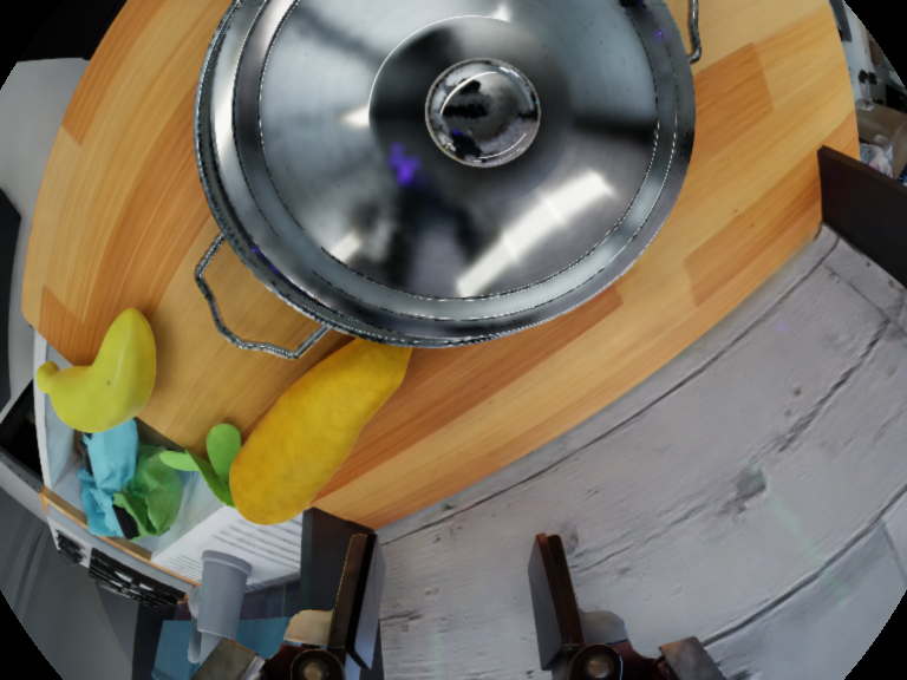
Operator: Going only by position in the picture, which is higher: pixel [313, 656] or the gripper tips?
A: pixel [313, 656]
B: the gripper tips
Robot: B
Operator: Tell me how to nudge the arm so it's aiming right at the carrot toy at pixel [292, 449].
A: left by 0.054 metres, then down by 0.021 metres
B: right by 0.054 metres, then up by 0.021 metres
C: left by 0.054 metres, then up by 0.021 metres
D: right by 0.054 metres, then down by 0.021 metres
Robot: C
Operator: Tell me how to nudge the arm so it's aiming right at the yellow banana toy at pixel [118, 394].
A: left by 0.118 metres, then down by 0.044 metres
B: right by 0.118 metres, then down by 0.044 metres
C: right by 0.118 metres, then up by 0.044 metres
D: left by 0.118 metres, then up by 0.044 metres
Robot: D
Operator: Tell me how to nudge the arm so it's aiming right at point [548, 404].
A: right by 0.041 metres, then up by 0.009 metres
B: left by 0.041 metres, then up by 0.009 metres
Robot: A
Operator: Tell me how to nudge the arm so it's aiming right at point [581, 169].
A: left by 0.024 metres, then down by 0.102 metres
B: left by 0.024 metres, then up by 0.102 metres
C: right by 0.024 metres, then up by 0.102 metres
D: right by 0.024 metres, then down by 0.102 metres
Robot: C
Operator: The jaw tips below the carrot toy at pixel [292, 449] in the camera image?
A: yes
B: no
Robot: A
